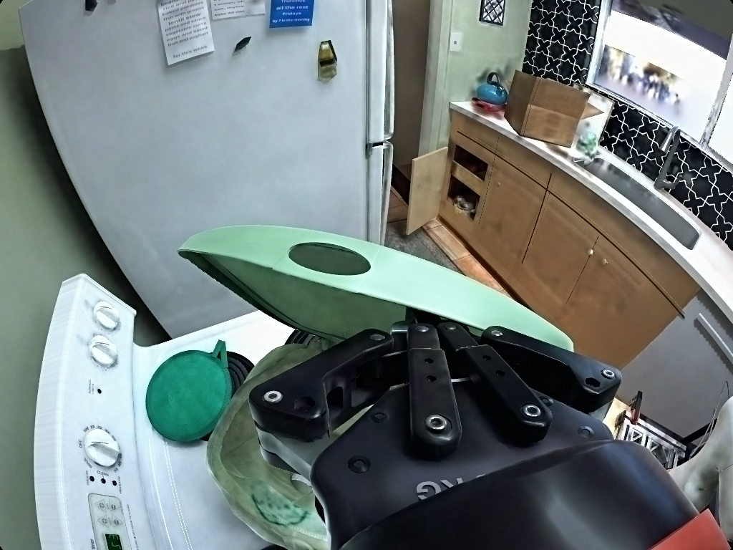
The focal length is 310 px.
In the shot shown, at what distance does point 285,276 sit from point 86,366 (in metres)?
0.37

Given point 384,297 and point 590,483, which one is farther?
point 384,297

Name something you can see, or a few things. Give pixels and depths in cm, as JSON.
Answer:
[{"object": "stove knob", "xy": [108, 313], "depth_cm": 39.4}, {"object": "refrigerator door", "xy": [377, 231], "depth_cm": 96.3}, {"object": "blue kettle", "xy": [494, 94], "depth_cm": 150.8}, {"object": "small coil stove burner", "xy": [232, 367], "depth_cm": 54.0}, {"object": "freezer door", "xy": [376, 99], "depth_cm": 65.9}]

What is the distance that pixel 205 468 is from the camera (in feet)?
1.36

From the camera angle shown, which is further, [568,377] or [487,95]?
[487,95]

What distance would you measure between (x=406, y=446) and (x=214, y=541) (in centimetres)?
52.3

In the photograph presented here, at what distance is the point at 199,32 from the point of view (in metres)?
0.39

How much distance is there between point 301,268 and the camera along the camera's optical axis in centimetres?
13.1

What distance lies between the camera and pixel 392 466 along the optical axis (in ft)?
0.20

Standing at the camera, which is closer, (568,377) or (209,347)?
(568,377)

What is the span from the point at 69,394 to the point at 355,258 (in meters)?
0.42

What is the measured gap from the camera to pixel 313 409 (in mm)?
75

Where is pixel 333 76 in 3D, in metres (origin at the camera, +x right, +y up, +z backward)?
(-0.069, 0.423, -0.575)

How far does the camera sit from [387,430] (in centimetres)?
7.2

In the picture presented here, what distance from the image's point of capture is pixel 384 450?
6.5 cm

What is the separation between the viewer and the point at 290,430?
7.4cm

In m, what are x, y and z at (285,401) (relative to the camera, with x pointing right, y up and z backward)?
(-0.022, -0.034, -0.077)

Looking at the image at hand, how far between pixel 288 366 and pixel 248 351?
0.975 ft
